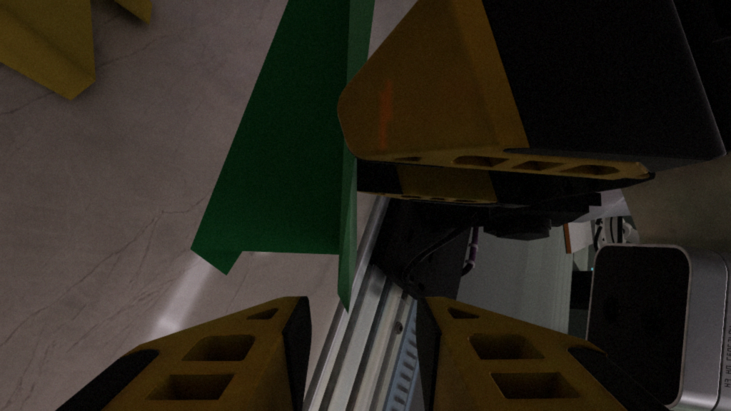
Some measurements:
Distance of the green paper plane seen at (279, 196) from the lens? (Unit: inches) About 5.8 in.
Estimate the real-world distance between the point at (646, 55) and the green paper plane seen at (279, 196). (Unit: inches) About 4.4 in.
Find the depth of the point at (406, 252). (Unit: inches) About 15.2 in.
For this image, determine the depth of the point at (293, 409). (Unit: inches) About 3.6 in.
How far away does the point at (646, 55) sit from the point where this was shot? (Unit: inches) About 2.8 in.
